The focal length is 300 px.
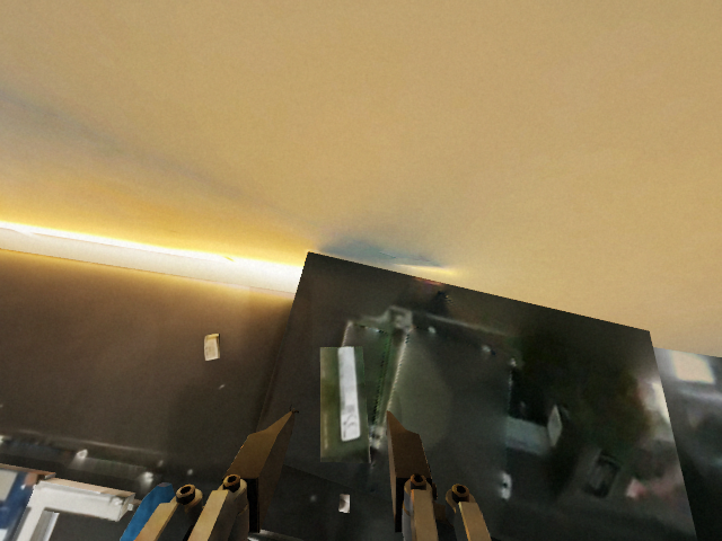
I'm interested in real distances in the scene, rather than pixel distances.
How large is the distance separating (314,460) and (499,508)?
0.10 meters

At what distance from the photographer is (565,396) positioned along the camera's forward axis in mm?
185

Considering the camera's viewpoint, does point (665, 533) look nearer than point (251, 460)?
No

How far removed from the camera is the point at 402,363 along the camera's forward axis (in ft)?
0.64

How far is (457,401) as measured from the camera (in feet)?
0.61

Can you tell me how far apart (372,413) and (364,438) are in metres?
0.01

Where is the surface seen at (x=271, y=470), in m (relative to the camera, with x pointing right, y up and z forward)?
(-0.036, -0.080, 0.120)

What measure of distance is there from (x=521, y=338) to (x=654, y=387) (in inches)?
3.18

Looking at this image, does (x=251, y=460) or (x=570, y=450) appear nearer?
(x=251, y=460)

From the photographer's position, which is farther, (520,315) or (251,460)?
(520,315)

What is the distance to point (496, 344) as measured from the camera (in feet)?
0.65

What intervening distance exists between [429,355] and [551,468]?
8.9cm

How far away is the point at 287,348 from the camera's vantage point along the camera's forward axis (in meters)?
0.20

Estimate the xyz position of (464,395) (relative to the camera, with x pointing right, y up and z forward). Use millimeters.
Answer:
(64, -77, 186)

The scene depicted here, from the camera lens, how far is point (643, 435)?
0.18 metres

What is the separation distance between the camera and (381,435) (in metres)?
0.18

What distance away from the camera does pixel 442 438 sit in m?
0.18
